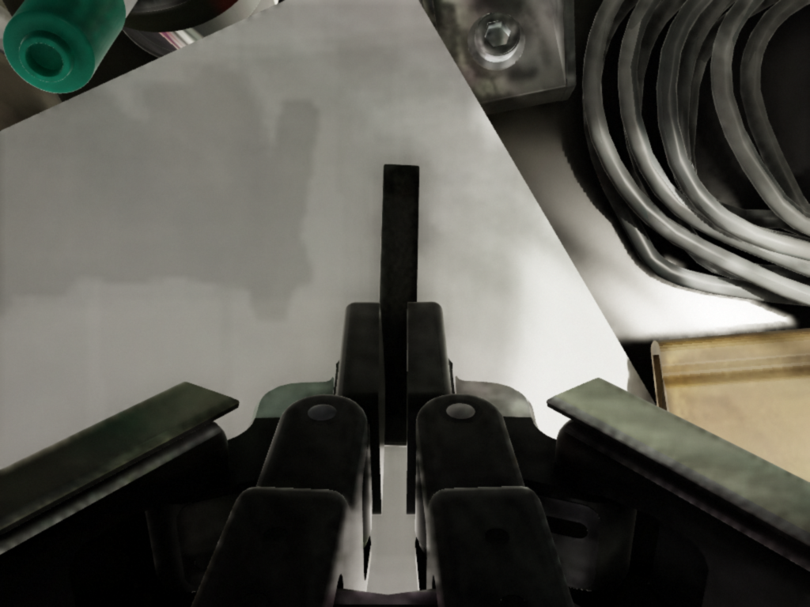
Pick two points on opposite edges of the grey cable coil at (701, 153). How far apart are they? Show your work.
Physical size ≈ 5.2 cm
Edges: (590, 153), (782, 153)
Size in the image = 782 - 590 = 192 px
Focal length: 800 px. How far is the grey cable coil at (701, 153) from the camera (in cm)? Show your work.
Depth = focal length × physical size / size in the image = 800 × 5.2 / 192 = 21.7 cm
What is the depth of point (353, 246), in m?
0.197
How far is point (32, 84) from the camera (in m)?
0.151
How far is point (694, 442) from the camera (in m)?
0.094
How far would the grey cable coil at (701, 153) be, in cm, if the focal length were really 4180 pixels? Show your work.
Depth = focal length × physical size / size in the image = 4180 × 5.2 / 192 = 113.2 cm
